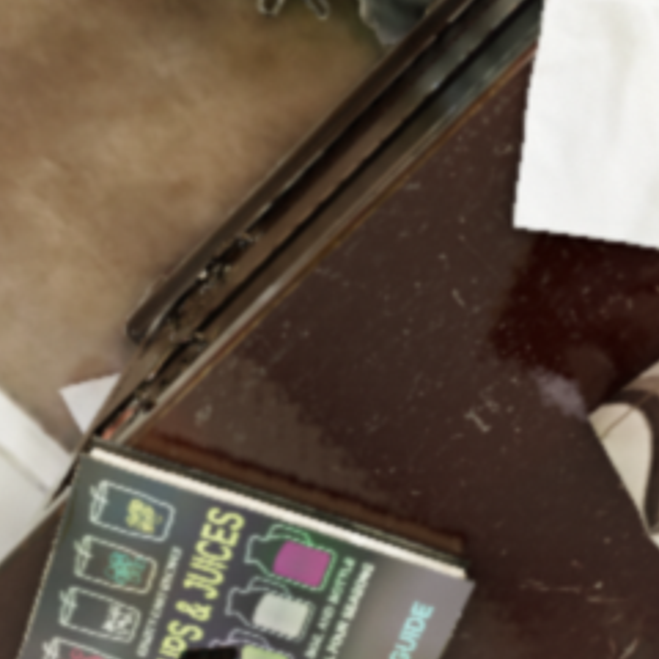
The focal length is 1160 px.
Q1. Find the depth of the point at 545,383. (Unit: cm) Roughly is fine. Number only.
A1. 60

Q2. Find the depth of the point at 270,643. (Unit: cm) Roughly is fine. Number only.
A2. 62

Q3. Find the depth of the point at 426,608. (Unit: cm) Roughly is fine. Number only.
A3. 61

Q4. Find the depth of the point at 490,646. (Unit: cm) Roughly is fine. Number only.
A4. 65

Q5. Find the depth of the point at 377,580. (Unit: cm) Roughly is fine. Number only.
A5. 61

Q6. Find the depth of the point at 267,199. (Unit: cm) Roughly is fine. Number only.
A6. 126

